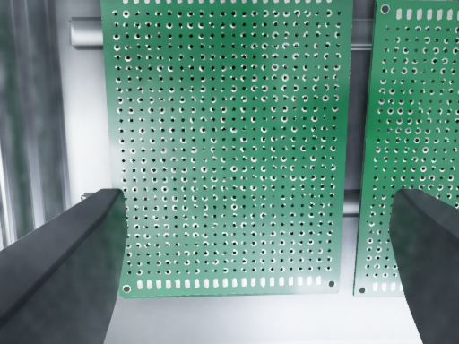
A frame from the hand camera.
1. I need the distance from the fingertips to the green circuit board seen at x=149, y=277. (in cm)
That's about 5.0 centimetres.
2. In the wrist camera, up or down from the end effector centerline, how far is the surface at x=94, y=81? (in cm)
Target offset 1.4 centimetres up.
3. how far do I still have to push forward to be even with the surface at x=442, y=160
(in cm)
3.7 centimetres ahead.
4. Would you say the surface at x=94, y=81 is left or right of the gripper?
Left!
5. Could you estimate how far the surface at x=180, y=145 is from the fingertips of the gripper? (in cm)
About 3.7 centimetres from the surface at x=180, y=145.
